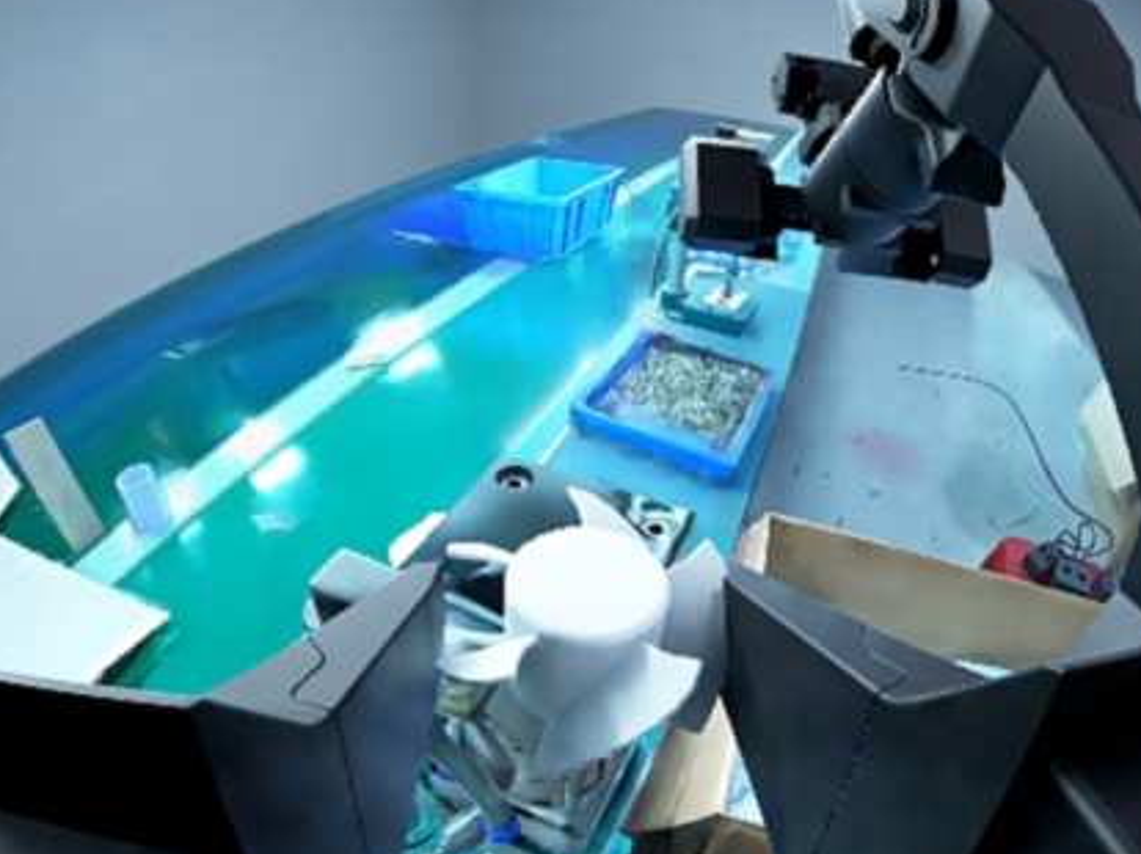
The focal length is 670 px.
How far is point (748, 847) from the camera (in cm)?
47.2
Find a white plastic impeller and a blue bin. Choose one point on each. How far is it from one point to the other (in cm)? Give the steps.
White plastic impeller: at (591, 632), depth: about 8.6 cm
Blue bin: at (566, 202), depth: about 134.6 cm
Gap in the image plane: about 64.4 cm
Depth gap = 134.6 - 8.6 = 126.0 cm
Straight-line distance = sqrt(gap in the image plane^2 + depth gap^2) = sqrt(64.4^2 + 126.0^2) = 141.5 cm
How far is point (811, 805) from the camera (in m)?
0.07
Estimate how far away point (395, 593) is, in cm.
9.2
